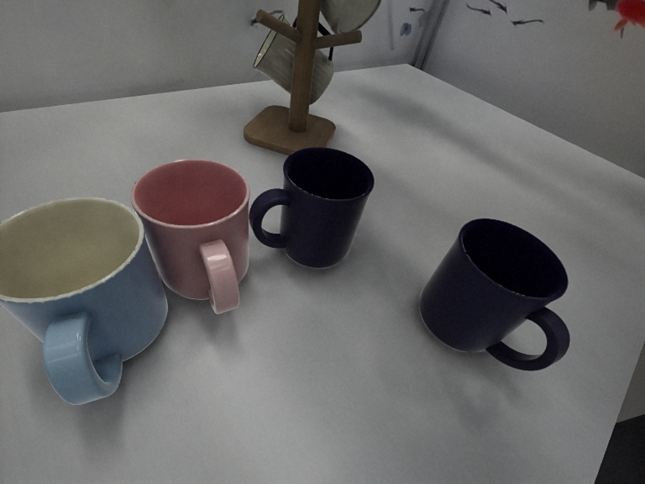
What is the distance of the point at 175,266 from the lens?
0.753 ft

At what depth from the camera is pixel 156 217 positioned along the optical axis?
25.2 cm

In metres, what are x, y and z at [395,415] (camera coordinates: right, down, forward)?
(0.055, 0.130, 0.231)

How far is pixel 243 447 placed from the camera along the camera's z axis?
0.202 meters

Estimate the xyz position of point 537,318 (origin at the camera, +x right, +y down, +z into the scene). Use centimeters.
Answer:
(15.1, 5.3, 21.6)

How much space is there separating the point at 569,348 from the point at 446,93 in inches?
26.04

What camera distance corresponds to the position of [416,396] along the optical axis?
24.3 cm

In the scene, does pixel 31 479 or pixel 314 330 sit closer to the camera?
pixel 31 479

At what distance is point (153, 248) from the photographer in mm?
227

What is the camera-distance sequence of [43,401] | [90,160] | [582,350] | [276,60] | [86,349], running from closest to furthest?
[86,349] < [43,401] < [582,350] < [90,160] < [276,60]

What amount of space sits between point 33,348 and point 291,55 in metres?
0.425

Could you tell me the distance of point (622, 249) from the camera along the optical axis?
0.424 m

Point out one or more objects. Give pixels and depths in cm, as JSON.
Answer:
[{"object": "wooden mug rack", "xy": [264, 128], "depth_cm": 46.8}, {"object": "dark blue mug", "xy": [338, 191], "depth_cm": 32.2}, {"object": "light blue mug", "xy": [70, 264], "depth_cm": 22.5}, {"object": "pink mug", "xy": [186, 216], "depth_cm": 28.2}]

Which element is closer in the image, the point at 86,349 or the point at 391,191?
the point at 86,349

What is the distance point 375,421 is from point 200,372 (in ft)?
0.441

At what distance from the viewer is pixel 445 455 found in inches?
8.58

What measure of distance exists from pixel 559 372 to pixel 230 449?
0.285 m

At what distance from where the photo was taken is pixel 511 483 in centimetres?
21.2
